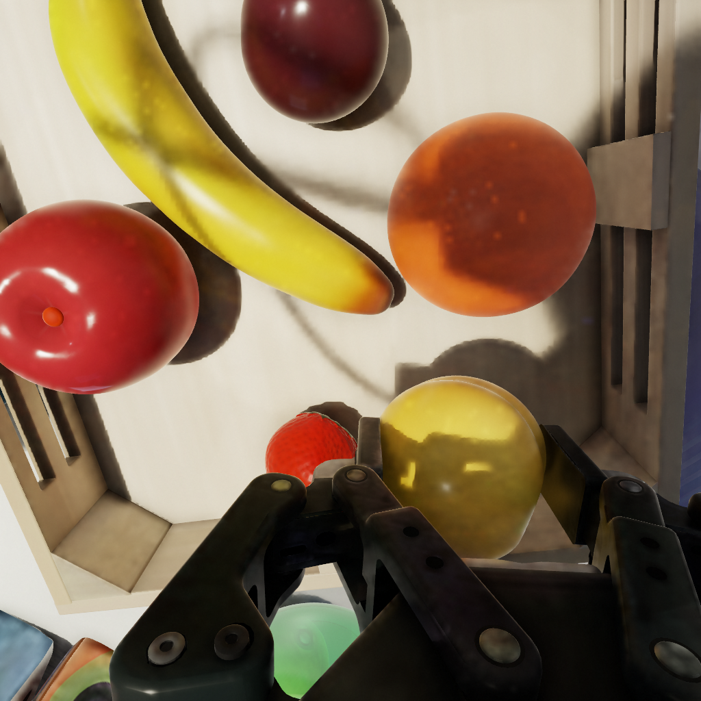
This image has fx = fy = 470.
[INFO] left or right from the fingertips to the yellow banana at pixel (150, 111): left
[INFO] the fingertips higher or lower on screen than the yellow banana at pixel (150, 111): lower
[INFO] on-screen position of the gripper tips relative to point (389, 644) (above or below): above
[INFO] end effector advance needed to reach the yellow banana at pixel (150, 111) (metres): 0.026
